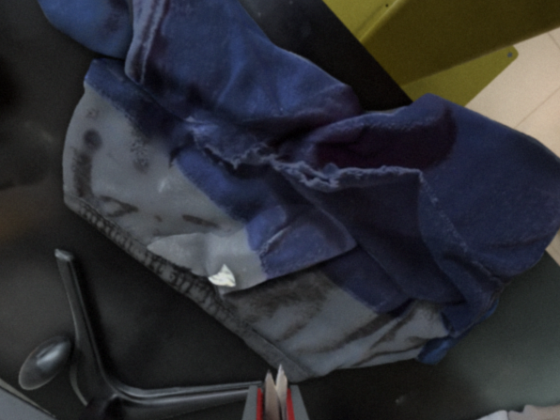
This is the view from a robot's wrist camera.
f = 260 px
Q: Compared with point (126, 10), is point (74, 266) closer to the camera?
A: No
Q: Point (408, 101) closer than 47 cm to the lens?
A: Yes
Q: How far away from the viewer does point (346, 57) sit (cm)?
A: 23.6
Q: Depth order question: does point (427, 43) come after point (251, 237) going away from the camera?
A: Yes
